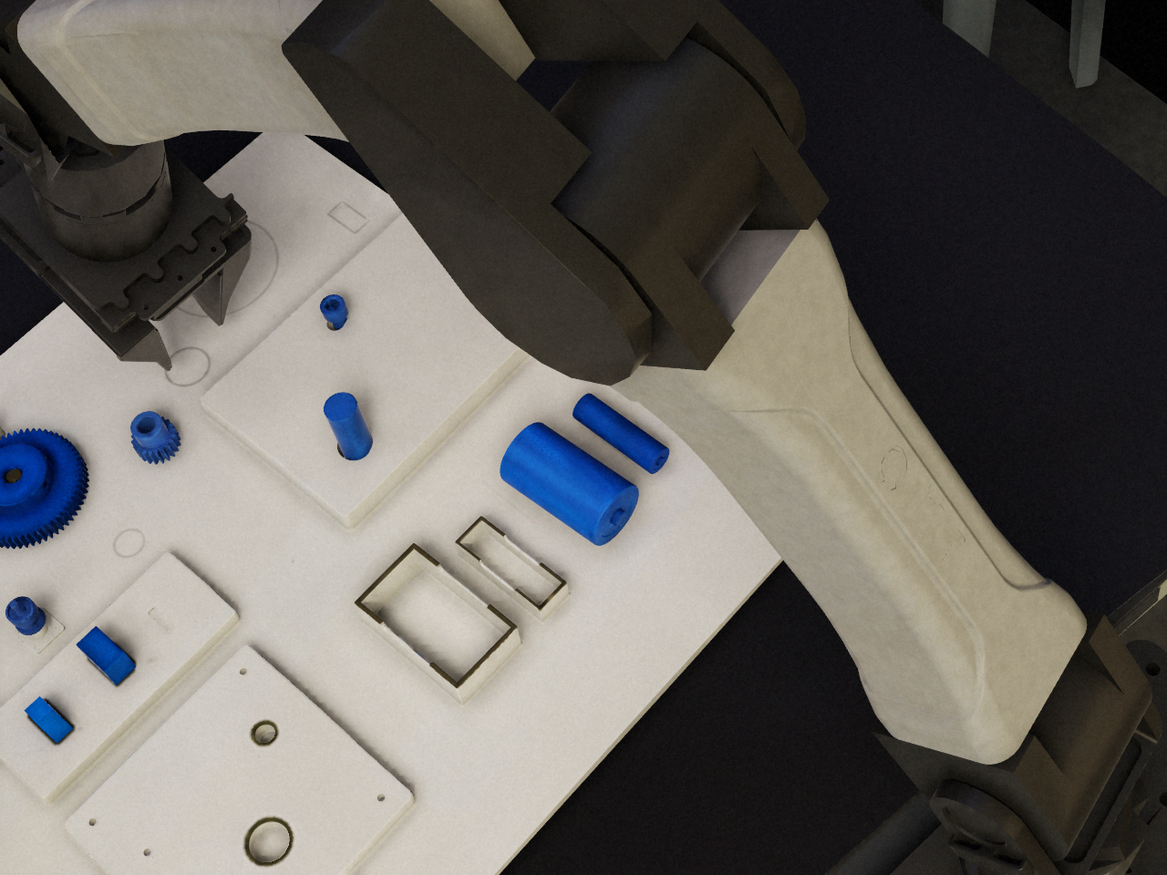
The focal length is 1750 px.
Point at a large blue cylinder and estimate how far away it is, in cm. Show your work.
Position in the image: (546, 482)
Edges: (510, 443), (626, 523)
Apparent size = sqrt((626 - 510)^2 + (523 - 443)^2) = 141 px
True size: about 6.5 cm
Depth = focal length * true size / apparent size = 1750 * 6.5 / 141 = 80.7 cm
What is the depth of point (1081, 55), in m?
1.931
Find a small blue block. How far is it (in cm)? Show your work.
Position in the image: (42, 714)
Edges: (31, 702), (65, 736)
Apparent size = sqrt((65 - 31)^2 + (736 - 702)^2) = 48 px
True size: about 2.2 cm
Depth = focal length * true size / apparent size = 1750 * 2.2 / 48 = 80.2 cm
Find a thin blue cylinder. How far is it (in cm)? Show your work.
Position in the image: (631, 443)
Edges: (577, 402), (664, 464)
Apparent size = sqrt((664 - 577)^2 + (464 - 402)^2) = 107 px
True size: about 5.2 cm
Depth = focal length * true size / apparent size = 1750 * 5.2 / 107 = 85.0 cm
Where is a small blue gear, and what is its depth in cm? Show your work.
Position in the image: (146, 434)
Edges: (138, 414), (169, 460)
Apparent size = sqrt((169 - 138)^2 + (460 - 414)^2) = 55 px
True size: about 2.7 cm
Depth = focal length * true size / apparent size = 1750 * 2.7 / 55 = 85.9 cm
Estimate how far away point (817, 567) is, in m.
0.555
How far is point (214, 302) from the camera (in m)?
0.844
